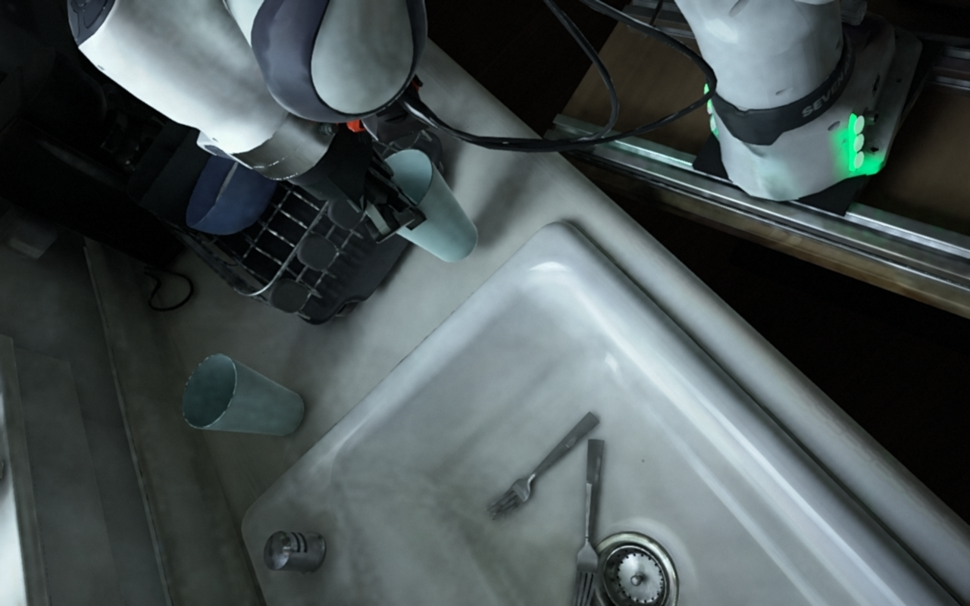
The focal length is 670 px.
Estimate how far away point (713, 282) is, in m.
1.614
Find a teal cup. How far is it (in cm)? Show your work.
Position in the image: (254, 408)
Endpoints: (184, 389), (301, 398)
Size in pixels = sqrt((301 - 184)**2 + (398 - 389)**2) = 117 px
True size ~ 13.9 cm
Distance from the camera = focal length * true size / size in pixels = 670 * 13.9 / 117 = 79.6 cm
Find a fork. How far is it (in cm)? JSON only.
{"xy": [579, 430], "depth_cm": 86.4}
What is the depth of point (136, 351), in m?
1.001
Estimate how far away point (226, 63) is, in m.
0.424
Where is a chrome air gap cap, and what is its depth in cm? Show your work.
Position in the image: (301, 559)
Endpoints: (263, 552), (325, 552)
Size in pixels = 325 - 263 = 62 px
True size ~ 6.7 cm
Distance from the camera = focal length * true size / size in pixels = 670 * 6.7 / 62 = 72.4 cm
